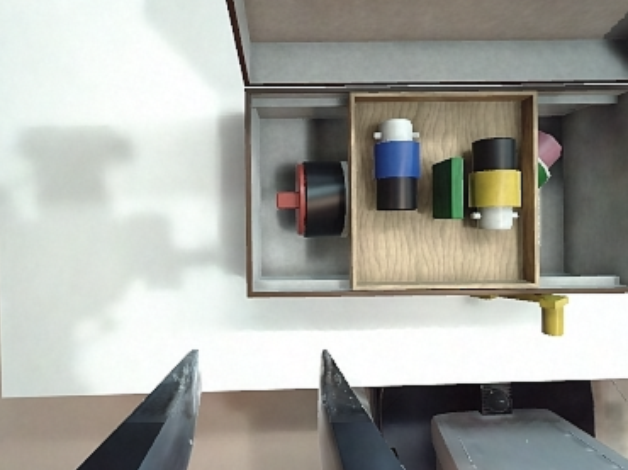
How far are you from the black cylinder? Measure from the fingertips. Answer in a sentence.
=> The black cylinder is 8.4 inches away.
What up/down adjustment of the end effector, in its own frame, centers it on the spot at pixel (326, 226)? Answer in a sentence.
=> The TCP, moving up or down in the end effector's frame to center on the spot at pixel (326, 226), needs to go 2.4 inches down.
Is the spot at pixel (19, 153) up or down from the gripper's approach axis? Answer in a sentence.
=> In gripper coordinates, the vertical direction toward the spot at pixel (19, 153) is down.
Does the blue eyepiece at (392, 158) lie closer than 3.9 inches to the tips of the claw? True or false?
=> False
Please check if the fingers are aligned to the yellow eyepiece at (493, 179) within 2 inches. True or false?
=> False
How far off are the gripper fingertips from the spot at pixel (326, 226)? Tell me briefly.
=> Roughly 8.3 inches.
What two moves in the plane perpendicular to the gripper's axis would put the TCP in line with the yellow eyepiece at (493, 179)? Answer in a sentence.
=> Aligning the claw with the yellow eyepiece at (493, 179) in the gripper's own frame takes 5.5 inches to the right and 0.6 inches down.
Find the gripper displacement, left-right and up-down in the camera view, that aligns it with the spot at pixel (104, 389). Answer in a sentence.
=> Go 6.4 inches to the left and 8.6 inches down.
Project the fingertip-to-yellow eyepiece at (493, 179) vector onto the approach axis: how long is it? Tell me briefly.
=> Looks like 6.9 inches.
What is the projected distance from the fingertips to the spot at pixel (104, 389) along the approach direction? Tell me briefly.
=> Still 7.3 inches.
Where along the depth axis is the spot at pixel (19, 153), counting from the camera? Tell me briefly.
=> Close to 14.6 inches.
